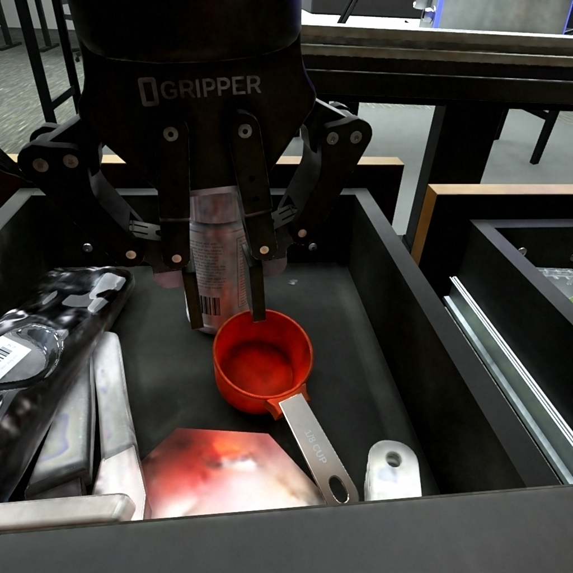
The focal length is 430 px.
The estimated depth of the small red measuring cup @ (255, 359) from the camera is 27 centimeters.
The point at (387, 102) sits 55 centimeters from the camera.
The camera is separated from the point at (542, 313) by 25 centimeters.
Straight-line distance, the point at (542, 313) to the small red measuring cup @ (255, 359): 17 centimeters.
From where the picture was taken, the point at (522, 558) is about 7 centimeters away.
The point at (362, 526) appears at a camera distance of 7 centimeters.
